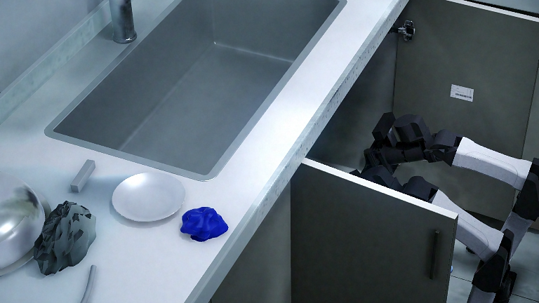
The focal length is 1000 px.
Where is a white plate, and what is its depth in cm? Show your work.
Position in the image: (141, 193)
Endpoints: (112, 197), (185, 197)
Apparent size = 185 - 112 = 73 px
Actual size ≈ 13.6 cm
Depth = focal length · actual size / apparent size = 1000 · 13.6 / 73 = 186.3 cm
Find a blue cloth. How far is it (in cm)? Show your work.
Position in the image: (205, 221)
Endpoints: (180, 230), (222, 217)
Apparent size = √((222 - 180)² + (230 - 217)²) = 44 px
Actual size ≈ 7.8 cm
Depth = focal length · actual size / apparent size = 1000 · 7.8 / 44 = 177.3 cm
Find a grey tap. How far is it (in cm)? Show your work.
Position in the image: (123, 34)
Endpoints: (112, 22), (133, 20)
Apparent size = √((133 - 112)² + (22 - 20)²) = 21 px
Actual size ≈ 4.7 cm
Depth = focal length · actual size / apparent size = 1000 · 4.7 / 21 = 223.8 cm
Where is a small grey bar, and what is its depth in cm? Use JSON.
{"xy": [90, 167], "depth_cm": 189.8}
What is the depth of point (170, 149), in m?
2.291
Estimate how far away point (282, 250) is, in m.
2.100
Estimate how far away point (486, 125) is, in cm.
265.6
